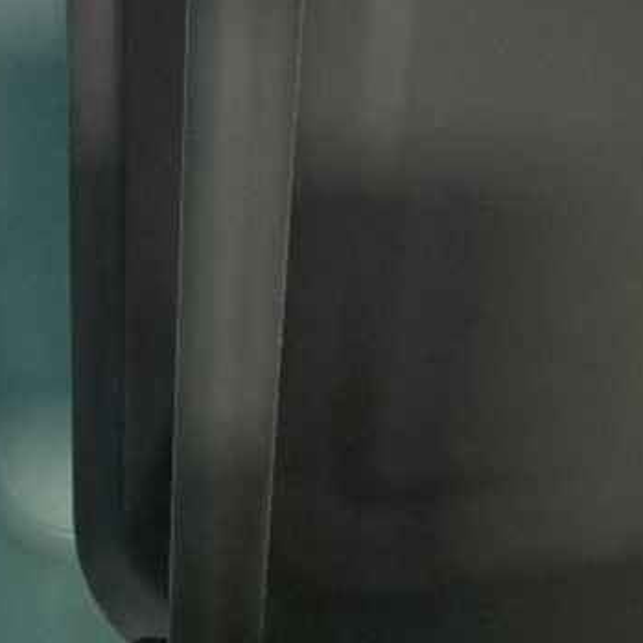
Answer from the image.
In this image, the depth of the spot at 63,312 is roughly 22.6 cm.
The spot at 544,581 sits 18.2 cm from the camera.
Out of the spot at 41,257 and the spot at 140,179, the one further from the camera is the spot at 41,257.
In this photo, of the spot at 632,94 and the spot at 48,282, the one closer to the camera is the spot at 632,94.
